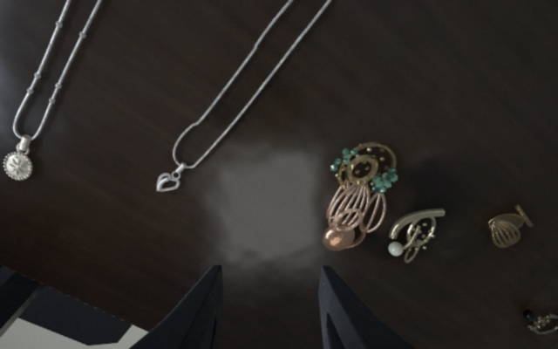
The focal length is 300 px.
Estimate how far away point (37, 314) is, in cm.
82.2
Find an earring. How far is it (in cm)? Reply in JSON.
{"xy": [383, 183], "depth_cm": 14.4}
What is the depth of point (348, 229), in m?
0.154
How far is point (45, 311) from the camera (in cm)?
81.8
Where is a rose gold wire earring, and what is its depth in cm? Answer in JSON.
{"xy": [330, 211], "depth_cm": 15.2}
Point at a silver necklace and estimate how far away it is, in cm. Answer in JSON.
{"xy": [289, 3], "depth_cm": 11.6}
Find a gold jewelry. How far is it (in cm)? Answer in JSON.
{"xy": [406, 219], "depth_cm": 15.8}
